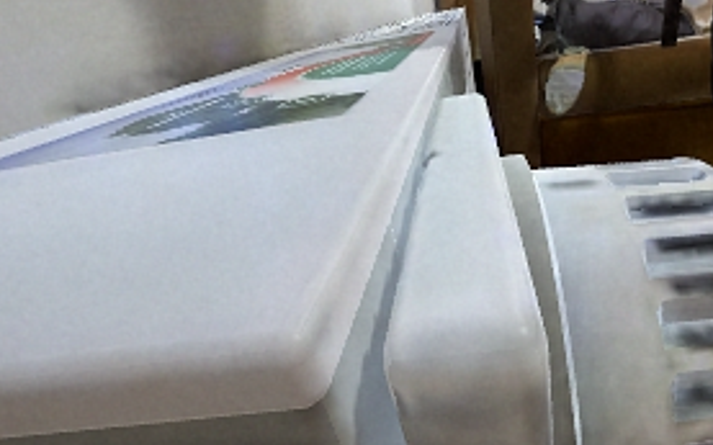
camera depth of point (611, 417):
4.1 centimeters
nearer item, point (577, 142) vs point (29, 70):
point (29, 70)
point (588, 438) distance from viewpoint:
4.2 centimeters
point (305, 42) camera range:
34.5 centimeters
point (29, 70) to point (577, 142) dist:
107.5 centimeters
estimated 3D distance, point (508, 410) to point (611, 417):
2.5 centimeters
